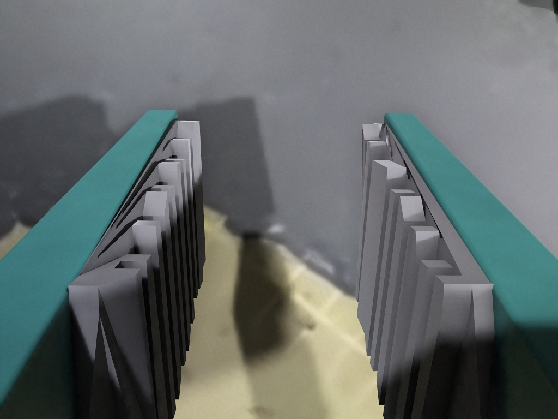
From the camera's viewpoint, the farther of the spot at pixel (368, 381) and the spot at pixel (428, 180) is the spot at pixel (368, 381).
The camera sees the spot at pixel (245, 113) at a depth of one hundred fifteen millimetres.
In this image, the depth of the spot at pixel (406, 38) is roughly one hundred thirteen millimetres.
The Euclidean distance from the spot at pixel (394, 78) to the spot at pixel (406, 38) measures eight millimetres.
In this image, the depth of the spot at pixel (97, 139) is roughly one hundred sixteen millimetres.
